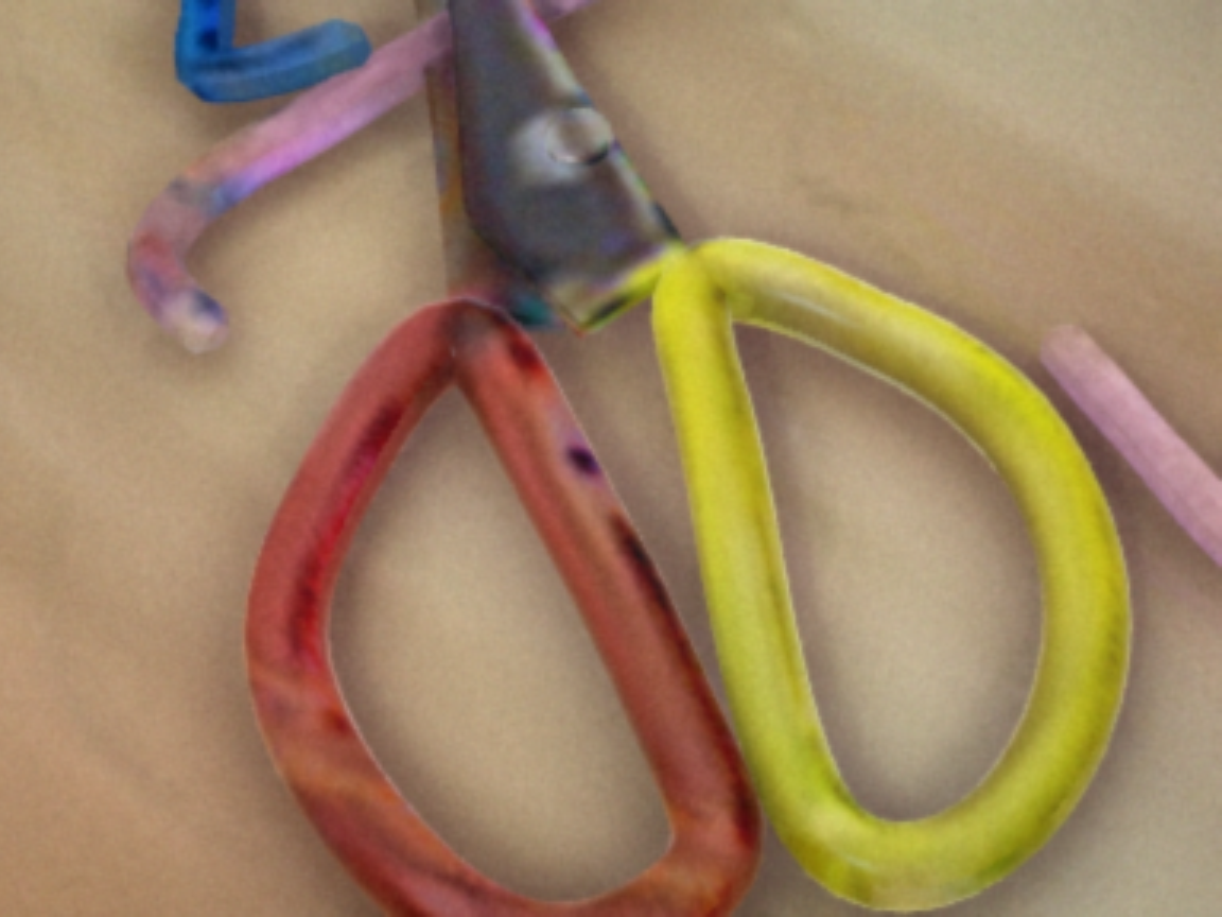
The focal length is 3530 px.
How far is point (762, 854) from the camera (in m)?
0.379
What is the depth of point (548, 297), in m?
0.418
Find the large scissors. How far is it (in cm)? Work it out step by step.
Position in the image: (590, 249)
Edge pixels: (325, 420), (1129, 649)
Span in pixels = √((1129 − 325)² + (649 − 420)²) = 836 px
True span ≈ 9.5 cm
Depth = focal length × true span / span in pixels = 3530 × 9.5 / 836 = 40.1 cm
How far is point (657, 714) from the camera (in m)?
0.385
